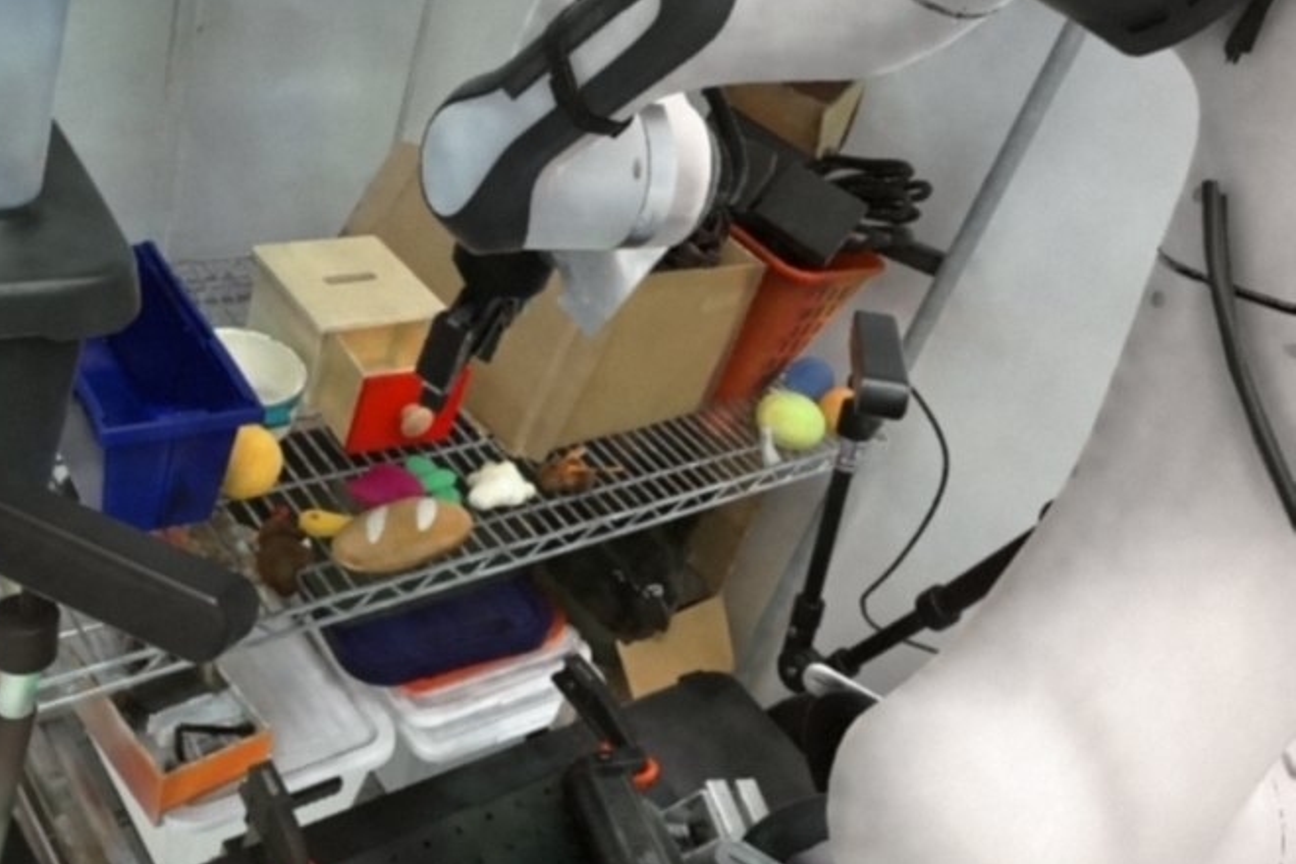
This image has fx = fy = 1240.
**Exceeds 0.03 metres in width: the toy bread loaf at x=387, y=540? (Y/N)**
Y

**How far off is the yellow-green ball at x=794, y=425 from the toy bread loaf at x=387, y=540, in m?**
0.55 metres

**How far into the scene is the yellow-green ball at x=794, y=425, counting from the camera, in m?**
1.40 metres

